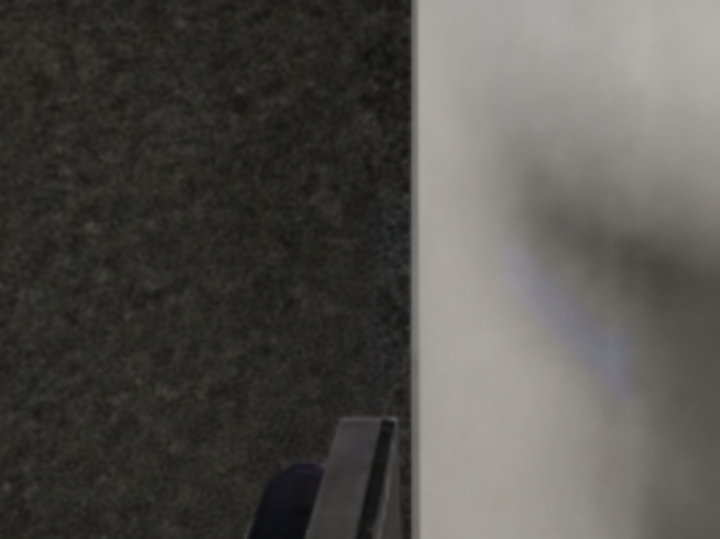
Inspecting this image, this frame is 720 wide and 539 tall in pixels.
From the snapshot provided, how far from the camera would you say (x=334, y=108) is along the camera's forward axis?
1040mm

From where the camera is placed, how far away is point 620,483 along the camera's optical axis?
0.819 ft

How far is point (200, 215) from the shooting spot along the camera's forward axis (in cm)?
103.1

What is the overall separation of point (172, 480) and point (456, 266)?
81.4 centimetres

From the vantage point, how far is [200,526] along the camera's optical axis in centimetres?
111.2

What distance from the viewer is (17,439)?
1039 millimetres

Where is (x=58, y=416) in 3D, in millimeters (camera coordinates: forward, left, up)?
(1044, 226, -110)

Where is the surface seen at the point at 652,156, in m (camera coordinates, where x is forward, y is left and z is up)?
(0.223, -0.050, 0.019)

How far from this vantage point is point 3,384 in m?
1.023

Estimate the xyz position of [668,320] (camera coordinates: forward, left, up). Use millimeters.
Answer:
(225, -53, -9)

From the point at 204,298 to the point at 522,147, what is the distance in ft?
2.618

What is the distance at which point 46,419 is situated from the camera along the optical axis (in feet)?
3.417

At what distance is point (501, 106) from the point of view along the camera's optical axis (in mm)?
278

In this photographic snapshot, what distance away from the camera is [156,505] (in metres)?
1.093
